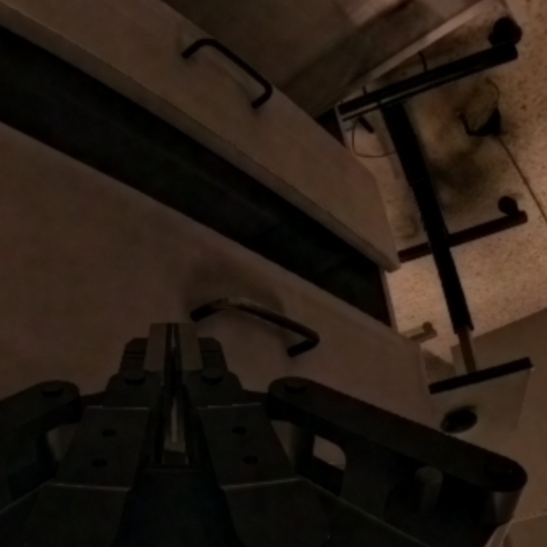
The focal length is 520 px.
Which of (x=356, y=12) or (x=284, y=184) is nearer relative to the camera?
(x=284, y=184)

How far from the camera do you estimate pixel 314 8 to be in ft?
2.235

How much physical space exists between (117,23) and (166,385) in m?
0.334

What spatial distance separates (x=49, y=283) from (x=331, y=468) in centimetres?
16.1

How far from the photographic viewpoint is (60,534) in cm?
5.3

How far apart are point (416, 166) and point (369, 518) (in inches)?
43.26

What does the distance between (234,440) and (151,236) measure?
220 millimetres

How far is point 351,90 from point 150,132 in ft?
1.070

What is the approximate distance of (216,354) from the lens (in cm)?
14.0

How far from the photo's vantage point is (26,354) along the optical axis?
0.195 m

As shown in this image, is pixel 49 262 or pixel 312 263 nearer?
pixel 49 262

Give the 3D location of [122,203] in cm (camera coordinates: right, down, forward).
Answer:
(-8.4, -4.0, 27.9)

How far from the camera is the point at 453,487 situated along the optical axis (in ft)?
0.269

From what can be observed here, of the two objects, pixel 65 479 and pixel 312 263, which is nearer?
pixel 65 479

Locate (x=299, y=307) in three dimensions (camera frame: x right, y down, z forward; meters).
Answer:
(0.019, 0.025, 0.385)

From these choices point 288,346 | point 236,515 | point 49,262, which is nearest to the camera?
point 236,515

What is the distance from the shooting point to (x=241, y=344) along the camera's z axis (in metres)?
0.312

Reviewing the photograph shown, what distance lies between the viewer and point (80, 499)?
60 millimetres

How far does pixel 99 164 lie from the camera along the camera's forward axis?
563 millimetres

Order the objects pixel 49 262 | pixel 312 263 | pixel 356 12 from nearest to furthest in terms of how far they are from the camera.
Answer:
pixel 49 262 < pixel 312 263 < pixel 356 12

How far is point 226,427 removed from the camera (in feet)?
0.282

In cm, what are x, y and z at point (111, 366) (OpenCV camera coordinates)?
(-7.5, 4.3, 22.8)

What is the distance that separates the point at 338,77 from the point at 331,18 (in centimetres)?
8.9
